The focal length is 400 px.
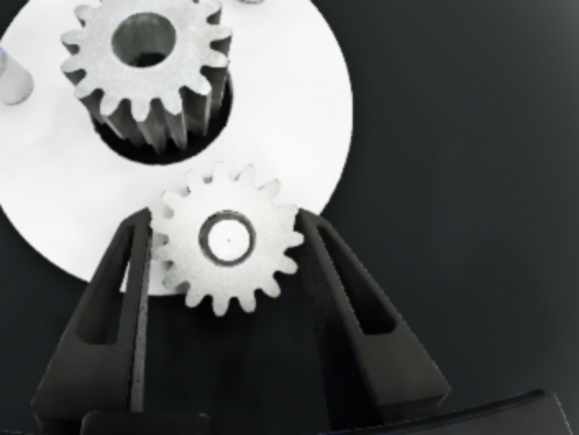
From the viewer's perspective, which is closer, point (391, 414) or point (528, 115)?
point (391, 414)

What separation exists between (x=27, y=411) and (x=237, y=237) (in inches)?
4.39

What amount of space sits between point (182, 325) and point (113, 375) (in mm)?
78

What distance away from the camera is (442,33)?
16.3 cm

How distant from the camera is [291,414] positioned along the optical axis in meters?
0.14

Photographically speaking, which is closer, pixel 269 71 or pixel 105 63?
pixel 105 63

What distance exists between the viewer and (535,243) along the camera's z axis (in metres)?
0.17

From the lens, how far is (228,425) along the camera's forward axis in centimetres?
13.8

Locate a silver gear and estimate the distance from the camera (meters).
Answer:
(127, 20), 0.084 meters

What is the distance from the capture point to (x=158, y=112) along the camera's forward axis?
0.316ft

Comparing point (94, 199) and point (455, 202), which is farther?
point (455, 202)

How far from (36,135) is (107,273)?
69 mm

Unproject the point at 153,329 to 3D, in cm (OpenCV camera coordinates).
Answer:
(-4.7, 4.0, 13.2)

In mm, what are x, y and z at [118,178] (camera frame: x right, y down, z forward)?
(-55, -13, 123)

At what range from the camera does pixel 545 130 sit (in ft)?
0.58

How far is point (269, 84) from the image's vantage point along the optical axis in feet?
0.44

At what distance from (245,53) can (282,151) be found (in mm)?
38

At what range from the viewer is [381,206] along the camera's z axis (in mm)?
153
